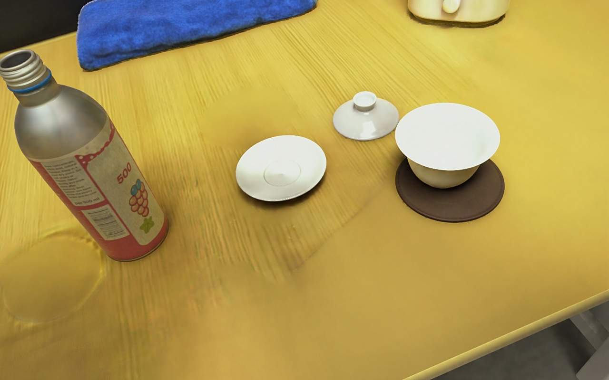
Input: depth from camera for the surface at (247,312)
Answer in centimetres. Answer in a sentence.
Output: I'd estimate 36.9 cm.
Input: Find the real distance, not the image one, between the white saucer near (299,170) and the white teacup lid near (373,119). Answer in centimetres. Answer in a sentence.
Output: That's roughly 10.1 cm.
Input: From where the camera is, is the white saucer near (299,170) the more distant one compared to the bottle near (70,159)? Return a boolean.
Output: true
